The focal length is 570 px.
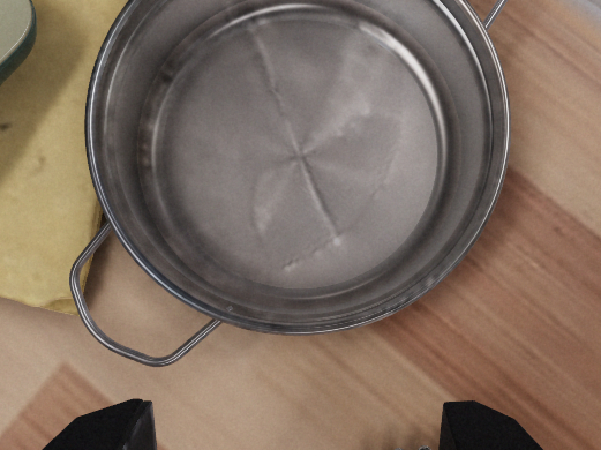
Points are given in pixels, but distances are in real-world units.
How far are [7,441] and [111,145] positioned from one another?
3.36 inches

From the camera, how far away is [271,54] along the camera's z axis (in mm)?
165

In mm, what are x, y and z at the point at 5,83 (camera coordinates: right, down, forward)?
(-81, -39, 158)

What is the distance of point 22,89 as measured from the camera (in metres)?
0.16

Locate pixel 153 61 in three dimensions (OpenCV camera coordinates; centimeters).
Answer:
(-3.9, -4.4, 15.4)

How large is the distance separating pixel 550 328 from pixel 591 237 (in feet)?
0.09

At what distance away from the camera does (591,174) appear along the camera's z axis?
0.16 metres

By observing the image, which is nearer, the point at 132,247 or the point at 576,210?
the point at 132,247

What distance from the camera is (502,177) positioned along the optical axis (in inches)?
5.12

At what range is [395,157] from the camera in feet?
0.53

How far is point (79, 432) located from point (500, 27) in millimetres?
151

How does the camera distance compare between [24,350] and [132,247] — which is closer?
[132,247]

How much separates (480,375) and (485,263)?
31mm

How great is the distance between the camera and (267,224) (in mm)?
158

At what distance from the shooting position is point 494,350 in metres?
0.15

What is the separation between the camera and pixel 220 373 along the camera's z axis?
6.08 inches
